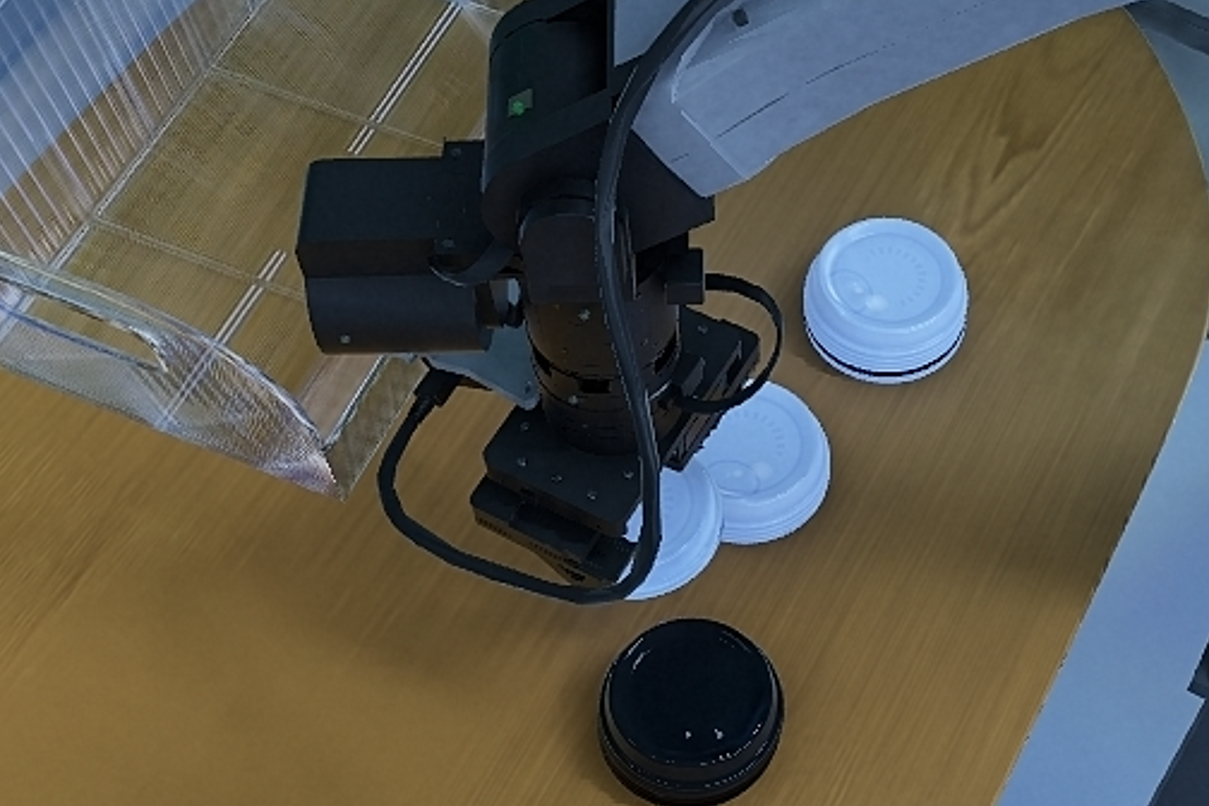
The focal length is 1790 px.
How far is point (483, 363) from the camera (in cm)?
71.7
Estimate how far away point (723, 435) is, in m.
0.857
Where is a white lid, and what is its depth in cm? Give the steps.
Pixel: (867, 308)
Edges: (804, 290), (966, 290)
Span in the image = 966 − 804 = 162 px
Real span ≈ 8.1 cm
Depth = focal length × real span ÷ span in the image = 1790 × 8.1 ÷ 162 = 89.5 cm
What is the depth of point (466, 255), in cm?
59.8
